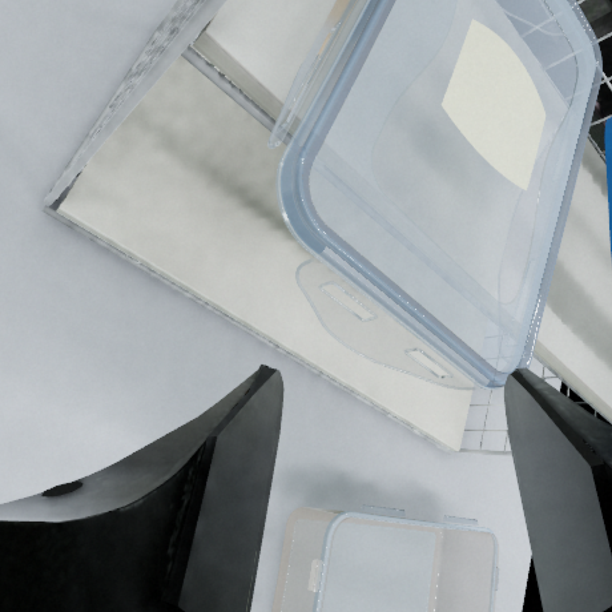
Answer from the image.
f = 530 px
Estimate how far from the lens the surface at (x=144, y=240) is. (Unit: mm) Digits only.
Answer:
333
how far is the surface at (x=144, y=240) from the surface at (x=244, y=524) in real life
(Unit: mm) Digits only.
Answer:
250
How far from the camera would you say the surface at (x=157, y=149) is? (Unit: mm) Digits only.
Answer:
348
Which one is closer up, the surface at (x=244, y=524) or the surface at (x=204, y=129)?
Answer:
surface at (x=244, y=524)
